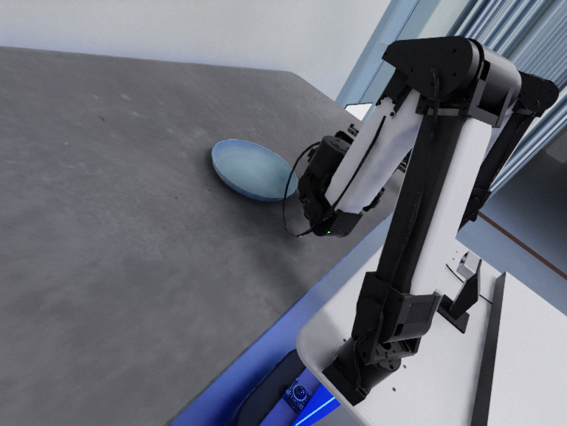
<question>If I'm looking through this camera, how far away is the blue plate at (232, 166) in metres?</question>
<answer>about 0.681 metres</answer>
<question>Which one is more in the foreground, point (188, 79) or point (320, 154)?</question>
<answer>point (320, 154)</answer>
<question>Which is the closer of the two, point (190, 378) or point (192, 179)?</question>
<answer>point (190, 378)</answer>
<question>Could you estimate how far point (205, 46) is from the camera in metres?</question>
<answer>about 1.027 metres</answer>
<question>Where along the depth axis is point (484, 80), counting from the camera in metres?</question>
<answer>about 0.288 metres</answer>
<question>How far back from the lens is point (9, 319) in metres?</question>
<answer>about 0.317 metres</answer>
